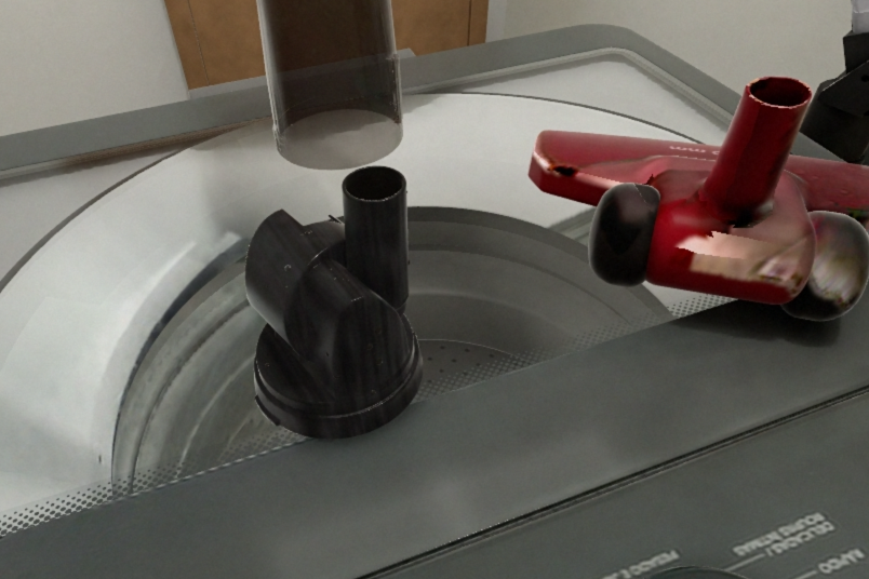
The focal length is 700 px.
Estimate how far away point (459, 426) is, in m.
0.337
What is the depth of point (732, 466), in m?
0.315
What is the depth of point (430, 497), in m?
0.310
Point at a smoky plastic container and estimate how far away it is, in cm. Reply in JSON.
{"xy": [331, 108], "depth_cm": 47.5}
